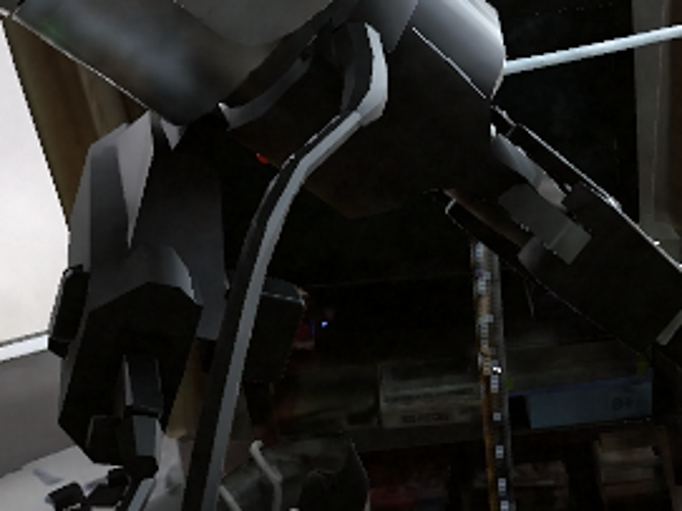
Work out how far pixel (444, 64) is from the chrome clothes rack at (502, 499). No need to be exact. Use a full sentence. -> Pixel (444, 64) and the chrome clothes rack at (502, 499) are 78 centimetres apart.
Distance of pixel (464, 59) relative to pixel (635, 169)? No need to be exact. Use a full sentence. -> The distance of pixel (635, 169) from pixel (464, 59) is about 174 centimetres.
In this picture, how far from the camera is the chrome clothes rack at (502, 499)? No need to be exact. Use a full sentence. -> In this image, the depth of the chrome clothes rack at (502, 499) is roughly 94 centimetres.
